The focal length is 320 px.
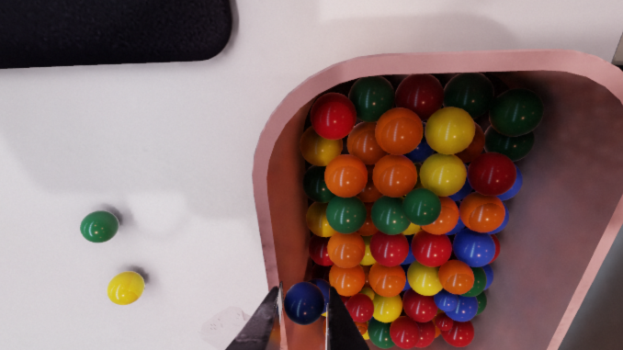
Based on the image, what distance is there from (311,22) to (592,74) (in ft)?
0.30

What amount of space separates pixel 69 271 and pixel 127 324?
5.1cm

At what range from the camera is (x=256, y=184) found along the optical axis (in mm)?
101

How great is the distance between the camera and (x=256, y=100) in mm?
142

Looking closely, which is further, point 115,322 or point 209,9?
point 115,322

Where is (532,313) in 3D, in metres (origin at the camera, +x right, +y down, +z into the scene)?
(0.097, 0.061, 0.137)

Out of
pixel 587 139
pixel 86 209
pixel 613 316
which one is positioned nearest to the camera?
pixel 587 139

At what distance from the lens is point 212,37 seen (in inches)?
5.02

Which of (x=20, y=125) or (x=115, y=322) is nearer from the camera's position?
(x=20, y=125)

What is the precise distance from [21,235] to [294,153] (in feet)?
0.55

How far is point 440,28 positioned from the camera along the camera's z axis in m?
0.13

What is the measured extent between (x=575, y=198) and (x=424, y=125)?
0.06 meters

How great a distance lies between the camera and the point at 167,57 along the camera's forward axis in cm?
13.2

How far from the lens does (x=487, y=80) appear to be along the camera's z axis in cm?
11.7

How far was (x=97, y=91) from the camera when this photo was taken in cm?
14.4

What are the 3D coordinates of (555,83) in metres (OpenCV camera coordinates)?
(0.076, -0.028, 0.099)

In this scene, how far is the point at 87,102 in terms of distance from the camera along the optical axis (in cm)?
14.6
